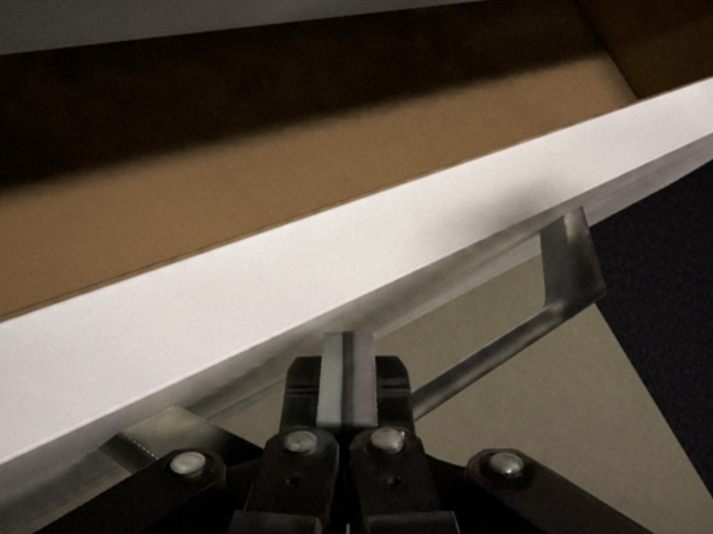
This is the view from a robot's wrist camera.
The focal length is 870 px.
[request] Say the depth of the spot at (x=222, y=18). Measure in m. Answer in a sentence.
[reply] The depth of the spot at (x=222, y=18) is 0.162m.
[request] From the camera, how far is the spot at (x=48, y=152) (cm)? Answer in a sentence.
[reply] The range from the camera to the spot at (x=48, y=152) is 32.8cm.
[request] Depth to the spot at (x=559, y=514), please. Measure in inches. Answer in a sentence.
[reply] Looking through the camera, the spot at (x=559, y=514) is about 5.0in away.
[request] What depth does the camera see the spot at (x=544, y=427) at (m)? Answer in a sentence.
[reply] In camera coordinates, the spot at (x=544, y=427) has a depth of 1.529m.
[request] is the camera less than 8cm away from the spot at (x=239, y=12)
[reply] no
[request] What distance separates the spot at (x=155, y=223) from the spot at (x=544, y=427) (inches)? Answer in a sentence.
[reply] The straight-line distance between the spot at (x=155, y=223) and the spot at (x=544, y=427) is 50.8in.
